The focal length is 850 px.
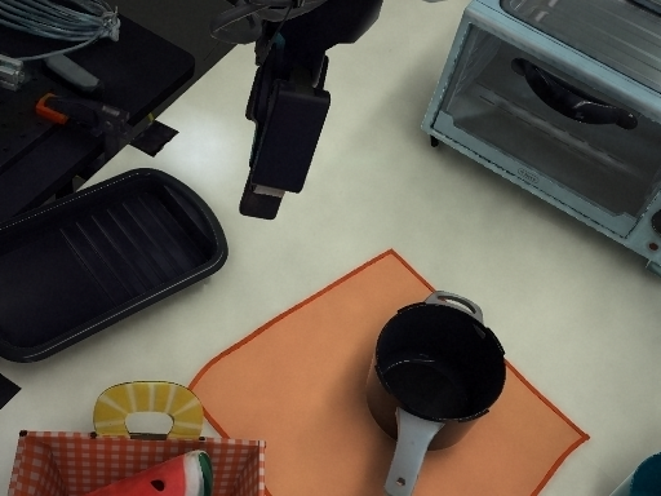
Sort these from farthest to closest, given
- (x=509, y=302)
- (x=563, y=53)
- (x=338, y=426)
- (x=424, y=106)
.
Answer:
(x=424, y=106), (x=509, y=302), (x=563, y=53), (x=338, y=426)

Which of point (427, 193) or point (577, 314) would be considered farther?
point (427, 193)

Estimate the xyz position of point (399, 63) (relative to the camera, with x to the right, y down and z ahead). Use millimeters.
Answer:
(90, -241, 1111)

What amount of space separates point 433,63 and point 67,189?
0.496 metres

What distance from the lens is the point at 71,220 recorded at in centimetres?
85.1

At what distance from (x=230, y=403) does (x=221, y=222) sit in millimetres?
212

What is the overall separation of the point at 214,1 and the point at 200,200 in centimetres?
167.4

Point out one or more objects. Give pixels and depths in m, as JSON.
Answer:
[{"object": "black saucepan", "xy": [439, 368], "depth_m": 0.824}, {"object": "black tray", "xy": [158, 222], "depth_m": 0.874}, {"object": "light blue toaster oven", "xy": [563, 125], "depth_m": 0.885}]

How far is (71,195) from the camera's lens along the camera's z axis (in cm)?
83.9

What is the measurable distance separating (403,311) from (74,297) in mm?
311

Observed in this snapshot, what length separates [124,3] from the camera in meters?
2.322

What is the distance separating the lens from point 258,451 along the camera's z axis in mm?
636

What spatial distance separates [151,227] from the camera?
2.850 ft

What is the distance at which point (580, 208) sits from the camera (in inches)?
36.93

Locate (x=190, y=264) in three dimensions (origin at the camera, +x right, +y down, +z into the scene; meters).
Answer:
(-0.140, 0.016, 0.850)

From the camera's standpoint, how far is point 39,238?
2.741ft

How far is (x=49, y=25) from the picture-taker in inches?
41.38

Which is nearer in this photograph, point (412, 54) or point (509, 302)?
point (509, 302)
